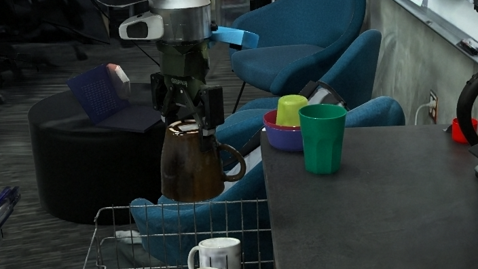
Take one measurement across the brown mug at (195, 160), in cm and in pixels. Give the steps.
Real size ≈ 13.0 cm
Edges: (161, 160), (245, 160)
Size in pixels = 245 − 161 = 84 px
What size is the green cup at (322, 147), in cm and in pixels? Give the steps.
Real size ≈ 13.2 cm
Edges: (322, 103), (322, 173)
Size in pixels = 173 − 103 = 70 px
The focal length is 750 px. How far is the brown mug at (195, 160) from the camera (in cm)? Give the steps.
Depth = focal length × real size / size in pixels = 750 × 13.0 / 84 = 116.1 cm
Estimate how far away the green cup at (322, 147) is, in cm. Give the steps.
Depth = focal length × real size / size in pixels = 750 × 13.2 / 70 = 141.4 cm
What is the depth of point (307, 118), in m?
1.320
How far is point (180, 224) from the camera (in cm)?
187.3
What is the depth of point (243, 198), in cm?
179.8
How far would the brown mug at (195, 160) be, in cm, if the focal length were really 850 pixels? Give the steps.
Depth = focal length × real size / size in pixels = 850 × 13.0 / 84 = 131.5 cm
